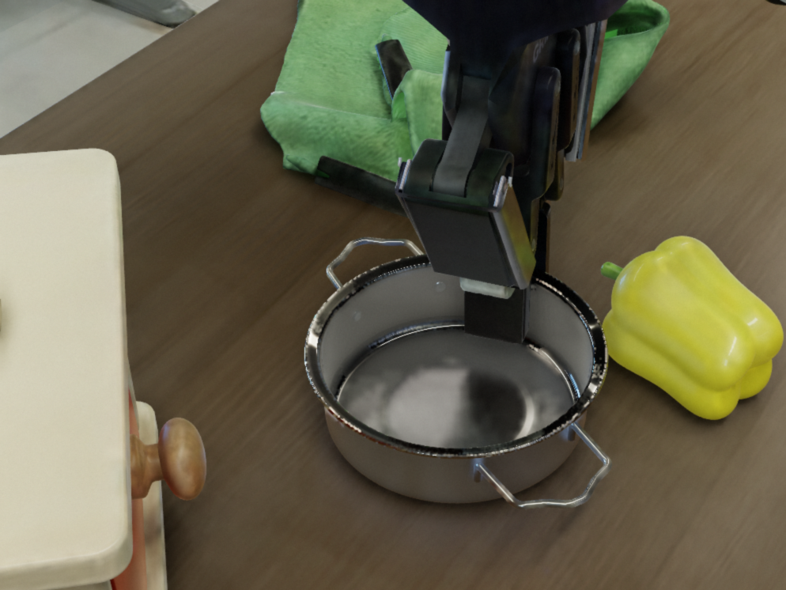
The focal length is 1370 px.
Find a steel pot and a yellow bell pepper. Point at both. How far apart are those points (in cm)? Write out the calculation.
Steel pot: pixel (527, 410), depth ~ 47.2 cm
Yellow bell pepper: pixel (656, 298), depth ~ 46.0 cm
Gap in the image plane ~ 5.8 cm
Depth gap = 47.2 - 46.0 = 1.2 cm
Straight-line distance = sqrt(gap in the image plane**2 + depth gap**2) = sqrt(5.8**2 + 1.2**2) = 5.9 cm
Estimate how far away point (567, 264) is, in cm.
53.5
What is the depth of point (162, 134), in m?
0.59
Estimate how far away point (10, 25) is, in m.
2.06
